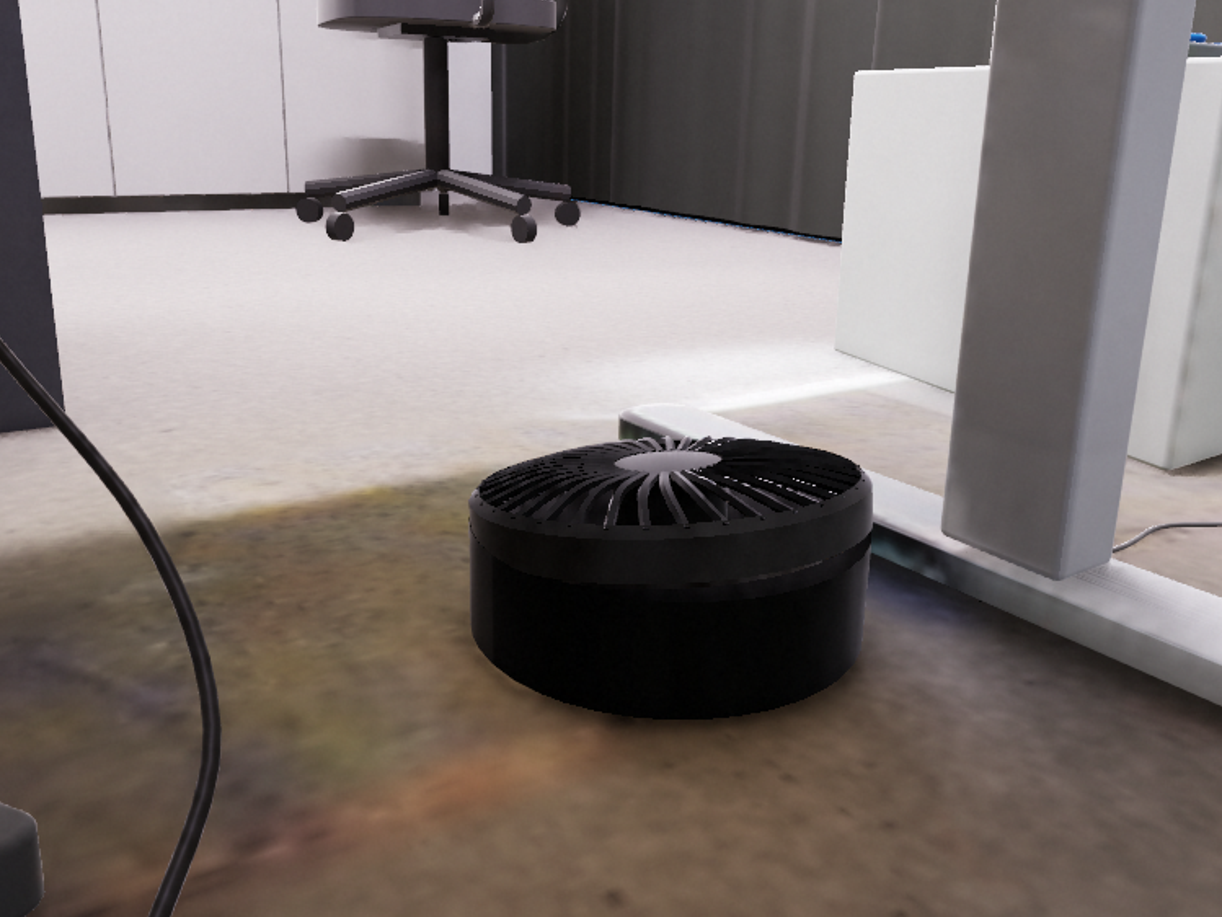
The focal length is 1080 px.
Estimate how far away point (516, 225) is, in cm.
218.2
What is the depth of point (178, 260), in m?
1.83
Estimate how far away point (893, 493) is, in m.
0.68
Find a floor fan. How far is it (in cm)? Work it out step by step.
Position in the image: (767, 609)
Endpoints: (470, 577), (867, 577)
Apparent size = 867 − 470 = 397 px
True size ≈ 19.2 cm
Distance = focal length × true size / apparent size = 1080 × 19.2 / 397 = 52.2 cm
